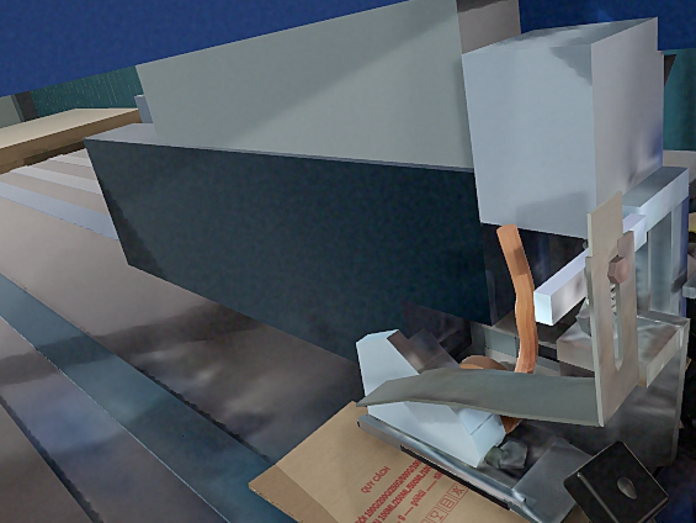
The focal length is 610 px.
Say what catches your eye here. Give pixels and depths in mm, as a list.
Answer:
- orange hose (531,342): 432 mm

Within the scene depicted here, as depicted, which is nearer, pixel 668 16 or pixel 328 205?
pixel 668 16

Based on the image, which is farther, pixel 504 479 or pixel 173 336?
pixel 173 336

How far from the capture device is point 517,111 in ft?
1.21

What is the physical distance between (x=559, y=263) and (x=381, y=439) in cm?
23.9

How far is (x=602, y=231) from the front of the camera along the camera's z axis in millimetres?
312

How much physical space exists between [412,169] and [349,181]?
7.7 centimetres

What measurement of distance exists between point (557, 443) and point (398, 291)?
19.1 centimetres

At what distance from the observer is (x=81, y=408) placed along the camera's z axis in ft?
2.73

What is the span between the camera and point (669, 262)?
0.42m

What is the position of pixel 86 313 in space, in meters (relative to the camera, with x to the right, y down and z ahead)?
(-0.478, 0.095, 1.122)

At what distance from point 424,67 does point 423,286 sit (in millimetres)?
178

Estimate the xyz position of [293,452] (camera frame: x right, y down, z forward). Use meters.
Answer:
(-0.055, 0.192, 0.621)

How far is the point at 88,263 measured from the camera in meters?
1.38

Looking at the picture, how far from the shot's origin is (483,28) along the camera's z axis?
16.10 inches

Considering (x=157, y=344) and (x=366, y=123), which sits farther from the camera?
(x=157, y=344)

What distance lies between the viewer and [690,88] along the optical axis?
1781mm

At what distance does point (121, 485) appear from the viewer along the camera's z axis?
67.6 centimetres
